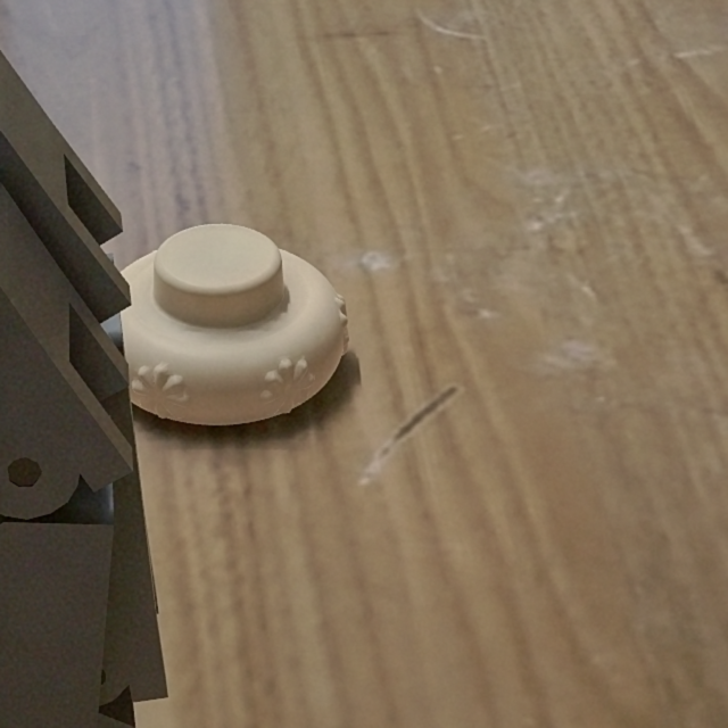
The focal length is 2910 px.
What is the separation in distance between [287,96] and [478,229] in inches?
2.87

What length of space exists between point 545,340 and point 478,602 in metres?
0.088

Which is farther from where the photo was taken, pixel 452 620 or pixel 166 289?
pixel 166 289

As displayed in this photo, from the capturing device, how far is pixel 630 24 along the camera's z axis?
72.5 centimetres

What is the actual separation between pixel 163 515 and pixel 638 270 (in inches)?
5.20

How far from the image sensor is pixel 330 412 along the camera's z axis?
58.9cm

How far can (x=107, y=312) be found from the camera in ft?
1.169

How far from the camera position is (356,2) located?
0.733 metres

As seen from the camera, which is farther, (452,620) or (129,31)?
(129,31)

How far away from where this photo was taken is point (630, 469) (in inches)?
22.63

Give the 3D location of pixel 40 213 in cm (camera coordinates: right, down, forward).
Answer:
(-3.9, -1.8, 34.8)

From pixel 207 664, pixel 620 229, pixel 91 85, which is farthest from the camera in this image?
pixel 91 85

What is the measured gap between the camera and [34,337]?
0.322 meters

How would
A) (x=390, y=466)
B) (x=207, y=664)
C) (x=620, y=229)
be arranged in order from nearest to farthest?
(x=207, y=664) → (x=390, y=466) → (x=620, y=229)

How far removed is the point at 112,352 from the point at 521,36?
0.385 m

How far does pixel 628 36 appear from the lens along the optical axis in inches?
28.35

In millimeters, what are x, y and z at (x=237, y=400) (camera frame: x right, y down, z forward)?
(-25, 7, 577)

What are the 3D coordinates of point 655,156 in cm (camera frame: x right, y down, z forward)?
(6.7, -4.8, 67.3)

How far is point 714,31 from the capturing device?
723 mm

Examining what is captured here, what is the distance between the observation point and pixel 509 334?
24.12 inches

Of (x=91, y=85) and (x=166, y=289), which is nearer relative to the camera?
(x=166, y=289)

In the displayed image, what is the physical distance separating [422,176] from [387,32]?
0.069 meters

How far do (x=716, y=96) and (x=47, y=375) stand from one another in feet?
1.299
